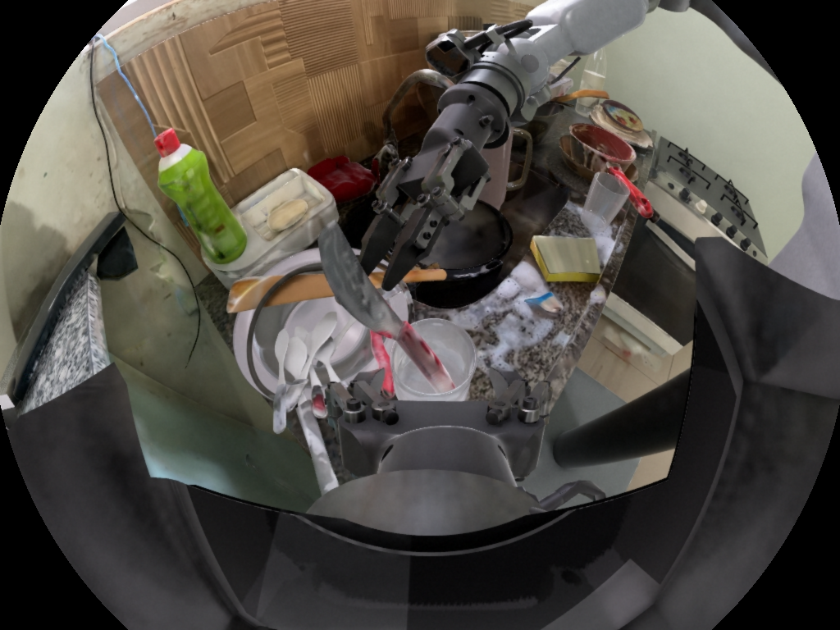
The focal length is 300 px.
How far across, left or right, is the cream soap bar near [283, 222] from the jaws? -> 8.7 inches to the left.
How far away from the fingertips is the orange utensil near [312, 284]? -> 8.1 inches.
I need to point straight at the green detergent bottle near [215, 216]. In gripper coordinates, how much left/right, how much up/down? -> 11.1 inches to the left, 6.4 inches up.
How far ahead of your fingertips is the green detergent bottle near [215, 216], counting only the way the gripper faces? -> 3.0 inches.
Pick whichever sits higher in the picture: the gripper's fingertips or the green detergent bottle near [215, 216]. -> The green detergent bottle near [215, 216].
